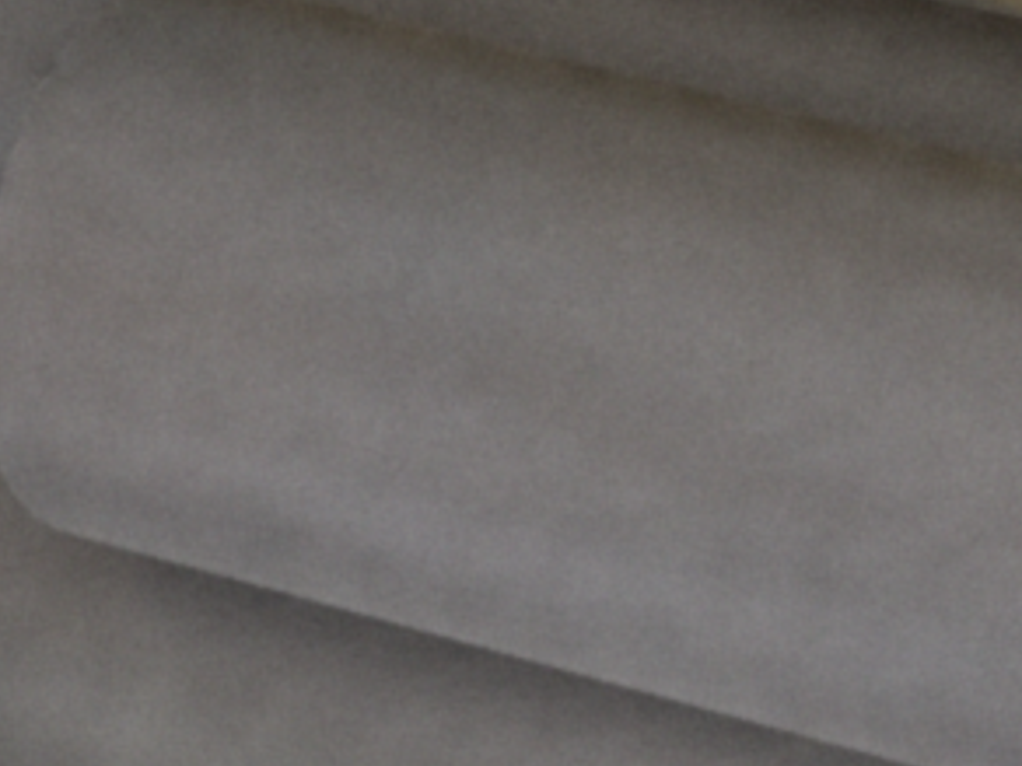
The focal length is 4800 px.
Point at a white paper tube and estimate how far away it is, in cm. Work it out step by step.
Position in the image: (631, 306)
Opposite edges: (648, 691), (793, 112)
Apparent size = √((793 - 648)² + (691 - 112)²) = 597 px
Real size ≈ 4.2 cm
Distance = focal length × real size / apparent size = 4800 × 4.2 / 597 = 33.8 cm
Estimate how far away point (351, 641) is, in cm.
37.1
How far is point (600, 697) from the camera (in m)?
0.364
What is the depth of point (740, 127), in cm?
33.7
